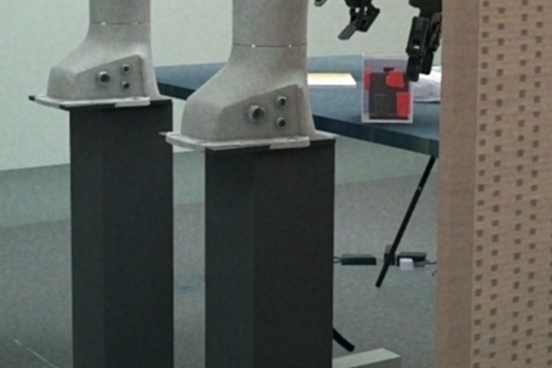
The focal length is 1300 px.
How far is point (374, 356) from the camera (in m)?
3.05
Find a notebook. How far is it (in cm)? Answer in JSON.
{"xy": [348, 79], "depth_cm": 257.7}
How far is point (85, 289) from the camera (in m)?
2.37
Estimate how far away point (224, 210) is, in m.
1.91
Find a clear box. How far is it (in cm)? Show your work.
Location: (377, 82)
Edge pixels: (387, 52), (387, 122)
Apparent size = 122 − 52 = 70 px
True size ≈ 11.9 cm
Distance from the camera = focal length × true size / apparent size = 1300 × 11.9 / 70 = 221.0 cm
